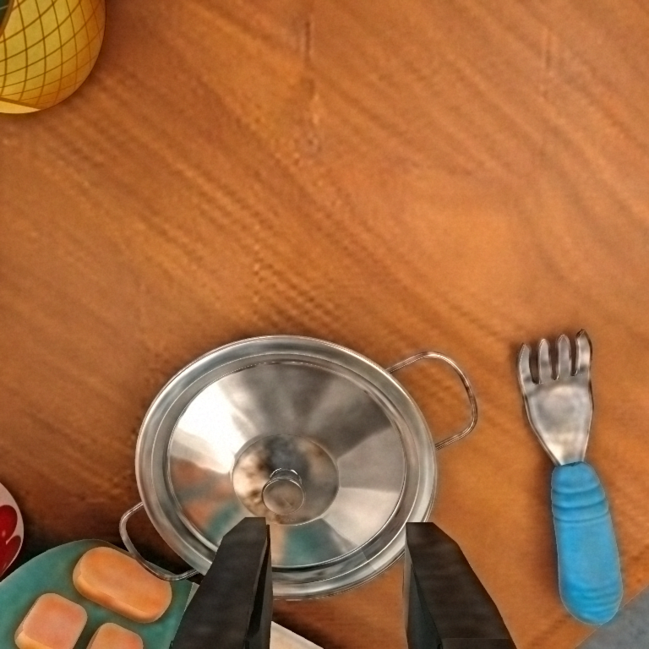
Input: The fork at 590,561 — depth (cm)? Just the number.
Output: 19.0
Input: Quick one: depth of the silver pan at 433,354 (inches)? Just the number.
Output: 6.1
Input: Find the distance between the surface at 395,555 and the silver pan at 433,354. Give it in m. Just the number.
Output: 0.074
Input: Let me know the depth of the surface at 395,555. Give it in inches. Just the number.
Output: 6.7
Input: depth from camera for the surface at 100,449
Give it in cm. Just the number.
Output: 19.5
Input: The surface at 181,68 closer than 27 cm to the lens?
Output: Yep.
